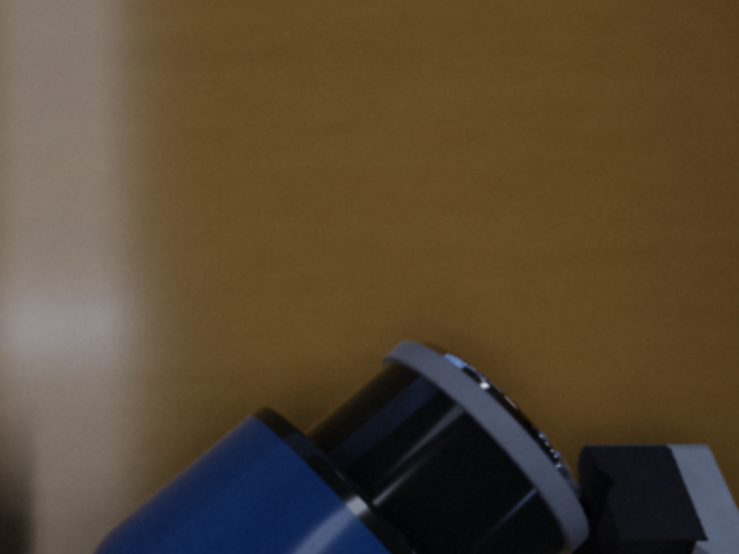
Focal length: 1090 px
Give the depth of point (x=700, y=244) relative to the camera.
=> ~16.3 cm
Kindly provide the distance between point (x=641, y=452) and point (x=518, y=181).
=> ~4.8 cm
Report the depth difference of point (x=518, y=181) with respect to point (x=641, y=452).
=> ~3.0 cm
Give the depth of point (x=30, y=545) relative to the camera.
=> ~14.5 cm
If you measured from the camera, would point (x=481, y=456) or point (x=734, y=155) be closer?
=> point (x=481, y=456)
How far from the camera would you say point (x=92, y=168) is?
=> ~15.8 cm
